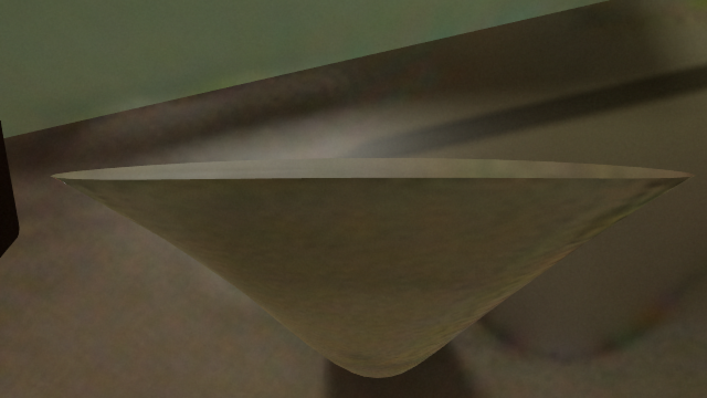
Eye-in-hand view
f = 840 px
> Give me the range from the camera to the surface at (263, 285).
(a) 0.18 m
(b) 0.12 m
(b) 0.12 m
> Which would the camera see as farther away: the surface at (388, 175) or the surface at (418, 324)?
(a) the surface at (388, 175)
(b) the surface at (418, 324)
(b) the surface at (418, 324)
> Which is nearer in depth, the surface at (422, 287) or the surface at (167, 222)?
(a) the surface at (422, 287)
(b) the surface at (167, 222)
(b) the surface at (167, 222)
